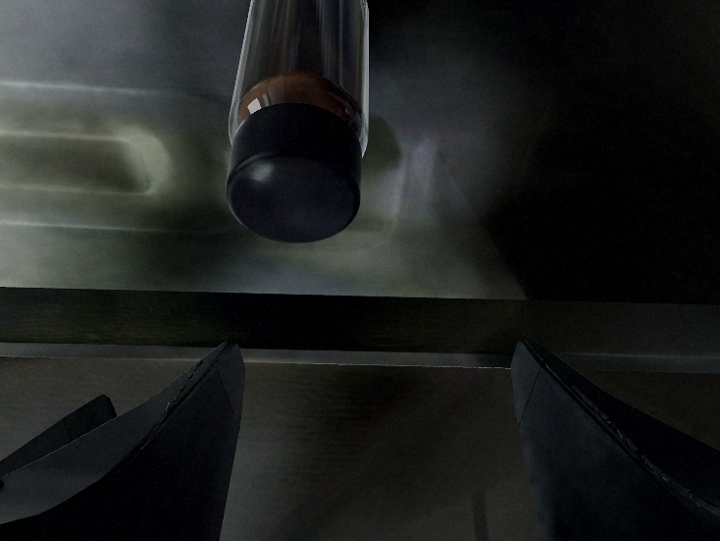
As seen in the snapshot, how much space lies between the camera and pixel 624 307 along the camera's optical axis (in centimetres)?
37.6

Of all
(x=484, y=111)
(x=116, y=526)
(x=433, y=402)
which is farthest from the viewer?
(x=433, y=402)

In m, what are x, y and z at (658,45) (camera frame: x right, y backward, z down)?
(0.109, -0.250, -0.082)

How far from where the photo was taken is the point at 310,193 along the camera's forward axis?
18.0 centimetres

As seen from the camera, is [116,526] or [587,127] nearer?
[116,526]

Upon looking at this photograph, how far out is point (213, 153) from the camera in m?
0.294

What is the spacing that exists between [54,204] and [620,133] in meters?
0.254

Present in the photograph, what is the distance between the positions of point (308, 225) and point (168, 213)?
0.154m

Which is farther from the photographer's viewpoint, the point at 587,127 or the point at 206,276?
the point at 206,276

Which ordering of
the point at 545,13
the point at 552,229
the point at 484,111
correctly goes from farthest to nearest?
the point at 552,229, the point at 484,111, the point at 545,13

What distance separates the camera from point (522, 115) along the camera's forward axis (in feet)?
0.906

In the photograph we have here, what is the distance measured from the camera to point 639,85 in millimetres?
264

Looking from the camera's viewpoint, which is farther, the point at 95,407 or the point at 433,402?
the point at 433,402

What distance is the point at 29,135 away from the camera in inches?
11.28

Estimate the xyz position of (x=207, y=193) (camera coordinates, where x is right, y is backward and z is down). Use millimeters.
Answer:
(-70, -313, -35)

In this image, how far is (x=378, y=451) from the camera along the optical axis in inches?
13.35

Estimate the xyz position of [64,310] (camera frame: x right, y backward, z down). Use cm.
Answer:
(-15.7, -36.2, 2.1)

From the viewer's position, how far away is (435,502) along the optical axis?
325mm

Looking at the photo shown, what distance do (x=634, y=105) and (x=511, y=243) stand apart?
9.1 centimetres

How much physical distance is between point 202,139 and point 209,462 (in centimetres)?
19.1

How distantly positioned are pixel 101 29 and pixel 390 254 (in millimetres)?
167

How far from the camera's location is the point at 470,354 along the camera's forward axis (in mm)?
357

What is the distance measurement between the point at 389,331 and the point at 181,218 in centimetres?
12.1
